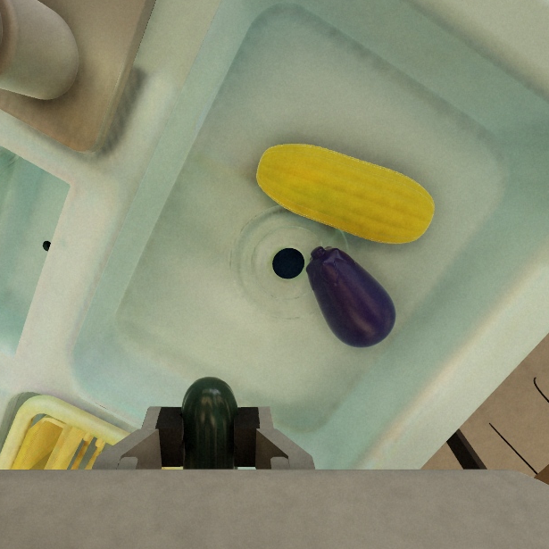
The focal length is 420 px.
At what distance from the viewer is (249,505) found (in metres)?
0.099

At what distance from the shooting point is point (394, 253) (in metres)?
0.247

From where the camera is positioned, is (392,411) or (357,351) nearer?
(392,411)

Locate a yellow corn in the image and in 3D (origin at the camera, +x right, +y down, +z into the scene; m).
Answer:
[357,187], at (0.037, -0.038, 0.205)

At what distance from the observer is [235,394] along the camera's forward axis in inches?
10.52

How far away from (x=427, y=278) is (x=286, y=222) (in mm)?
86

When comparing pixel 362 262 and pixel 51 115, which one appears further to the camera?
pixel 362 262

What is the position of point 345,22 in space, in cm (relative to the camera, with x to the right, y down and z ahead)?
(2.9, -10.6, 20.7)

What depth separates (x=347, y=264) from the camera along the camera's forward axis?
21.7 centimetres

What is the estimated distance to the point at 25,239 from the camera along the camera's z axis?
220 mm

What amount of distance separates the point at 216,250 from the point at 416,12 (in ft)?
0.441

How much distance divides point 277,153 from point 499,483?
0.522 feet

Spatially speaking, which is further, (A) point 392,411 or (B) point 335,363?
(B) point 335,363

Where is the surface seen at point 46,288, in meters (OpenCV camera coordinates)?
(-0.106, 0.007, 0.188)

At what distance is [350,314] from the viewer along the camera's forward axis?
21.6cm

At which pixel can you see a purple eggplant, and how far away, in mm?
(352, 319), 217 mm

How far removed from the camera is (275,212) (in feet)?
0.792

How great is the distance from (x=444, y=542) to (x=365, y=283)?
13.7cm

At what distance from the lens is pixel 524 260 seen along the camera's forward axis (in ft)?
0.641
